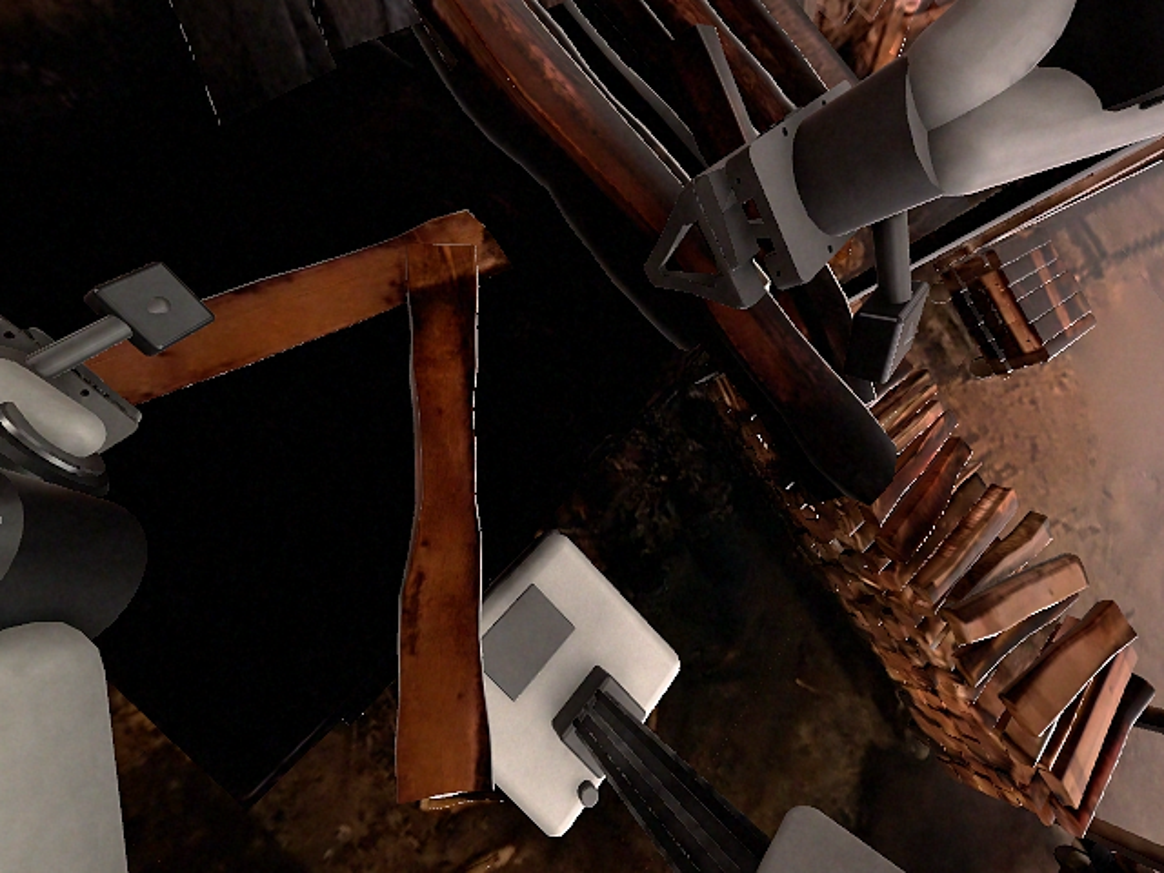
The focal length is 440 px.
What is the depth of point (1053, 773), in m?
1.049
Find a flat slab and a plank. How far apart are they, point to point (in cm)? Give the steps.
Flat slab: pixel (433, 752), depth ≈ 33.4 cm
Plank: pixel (1075, 766), depth ≈ 106.8 cm
Gap in the image plane ≈ 141.4 cm
Depth gap = 106.8 - 33.4 = 73.4 cm
Total distance = √(gap in the image plane² + depth gap²) = √(141.4² + 73.4²) = 159.3 cm
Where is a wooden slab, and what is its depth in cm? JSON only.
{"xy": [555, 88], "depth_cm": 27.5}
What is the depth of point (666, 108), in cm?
55.5
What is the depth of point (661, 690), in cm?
107.2
